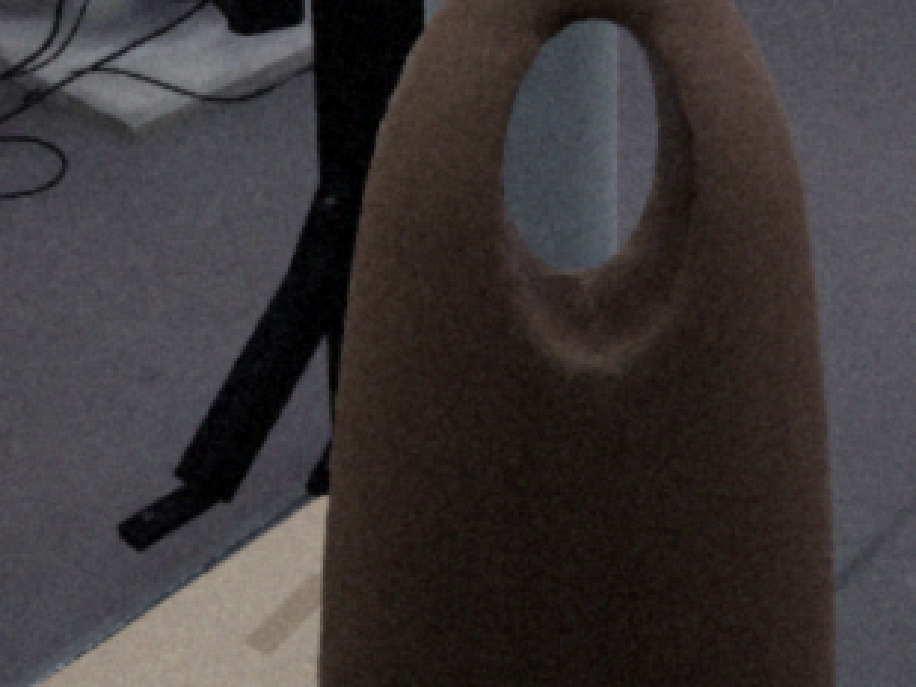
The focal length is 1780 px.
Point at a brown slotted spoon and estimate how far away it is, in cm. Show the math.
Location: (532, 584)
Endpoints: (329, 469), (830, 469)
Size in the image = 830 - 329 = 501 px
True size ≈ 2.2 cm
Distance from the camera = focal length · true size / size in the image = 1780 · 2.2 / 501 = 7.8 cm
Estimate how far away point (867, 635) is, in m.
1.525
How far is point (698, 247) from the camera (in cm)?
7.2
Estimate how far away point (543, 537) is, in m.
0.072
